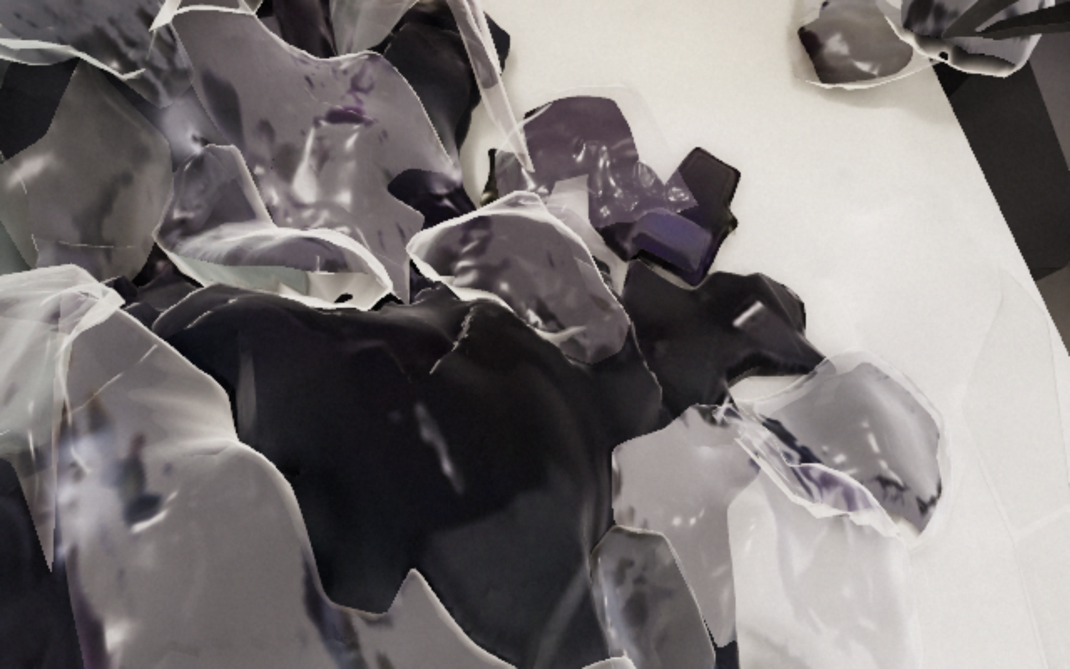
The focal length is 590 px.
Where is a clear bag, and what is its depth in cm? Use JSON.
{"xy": [721, 479], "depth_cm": 29.2}
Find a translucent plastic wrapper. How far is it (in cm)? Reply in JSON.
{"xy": [228, 250], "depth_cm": 21.8}
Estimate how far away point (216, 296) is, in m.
0.216
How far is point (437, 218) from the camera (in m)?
0.352
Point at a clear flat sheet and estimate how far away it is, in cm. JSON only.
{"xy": [1012, 345], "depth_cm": 36.3}
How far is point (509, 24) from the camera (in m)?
0.457
